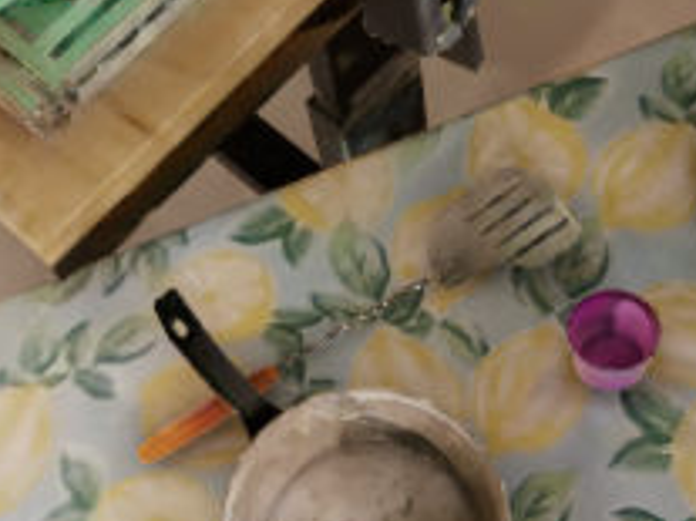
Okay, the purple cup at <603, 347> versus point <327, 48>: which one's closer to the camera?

The purple cup at <603, 347> is the nearer one.

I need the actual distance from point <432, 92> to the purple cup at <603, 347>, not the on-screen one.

roughly 100.5 cm

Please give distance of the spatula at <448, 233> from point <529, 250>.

It comes to 5.4 cm.

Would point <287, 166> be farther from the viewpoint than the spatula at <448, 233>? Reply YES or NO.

YES

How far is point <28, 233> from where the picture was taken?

The camera is 85.6 cm from point <28, 233>.

